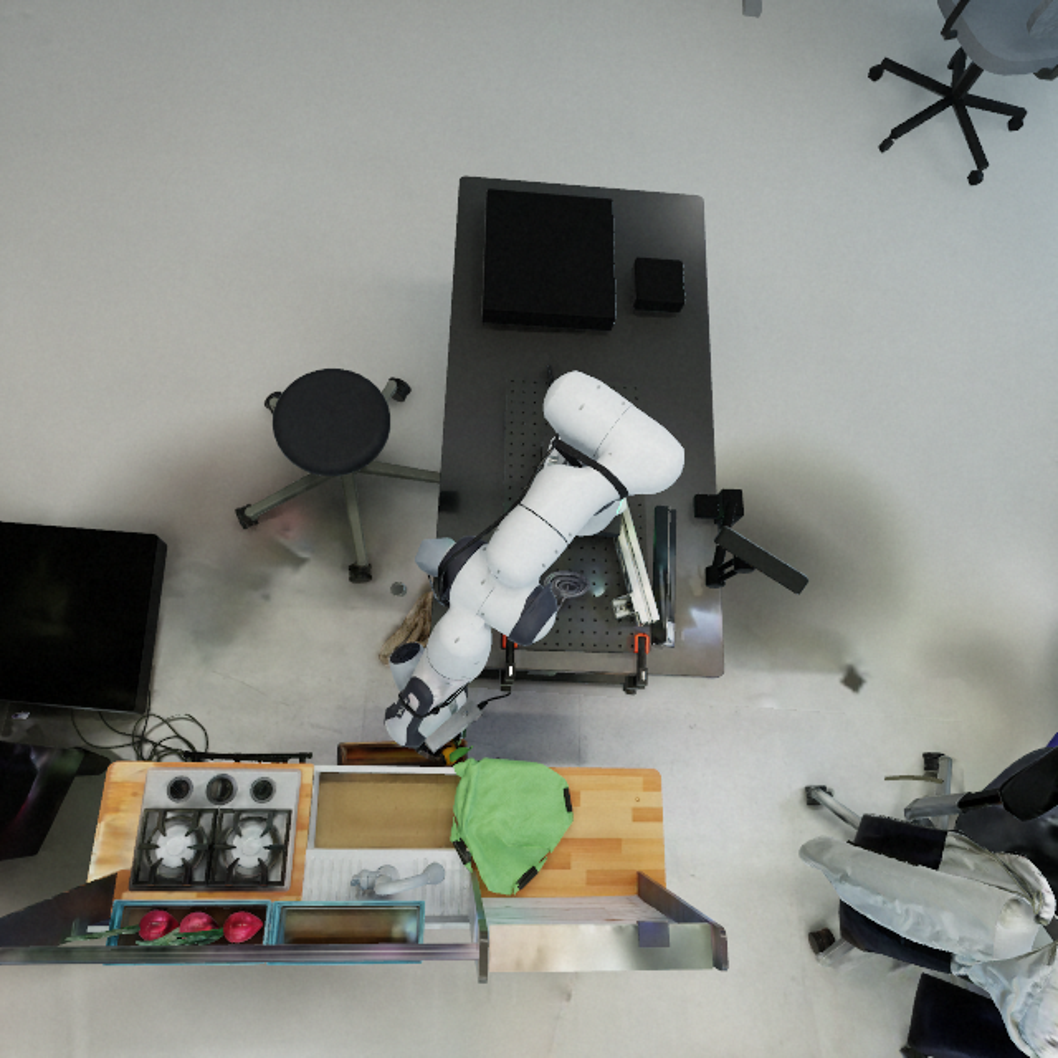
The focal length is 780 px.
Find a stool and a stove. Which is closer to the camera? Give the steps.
Stool: pixel (343, 438), depth ≈ 198.2 cm
Stove: pixel (237, 847), depth ≈ 150.1 cm
Compare the depths: 150.1 < 198.2
Closer: stove
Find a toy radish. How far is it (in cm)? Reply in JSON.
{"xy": [237, 926], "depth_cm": 133.3}
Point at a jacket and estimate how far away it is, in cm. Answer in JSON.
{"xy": [967, 931], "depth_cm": 138.2}
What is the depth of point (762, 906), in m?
2.121
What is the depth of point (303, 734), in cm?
213.8
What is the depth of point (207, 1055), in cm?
188.6
